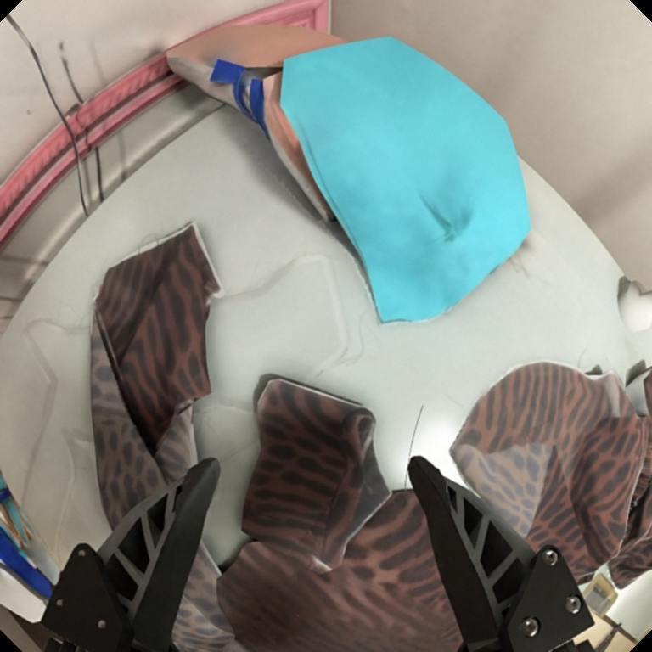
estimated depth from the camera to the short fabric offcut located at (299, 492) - 151 millimetres
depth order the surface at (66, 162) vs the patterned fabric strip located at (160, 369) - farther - the surface at (66, 162)
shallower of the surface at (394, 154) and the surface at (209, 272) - the surface at (394, 154)
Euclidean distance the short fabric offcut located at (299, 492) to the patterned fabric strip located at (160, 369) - 105 millimetres
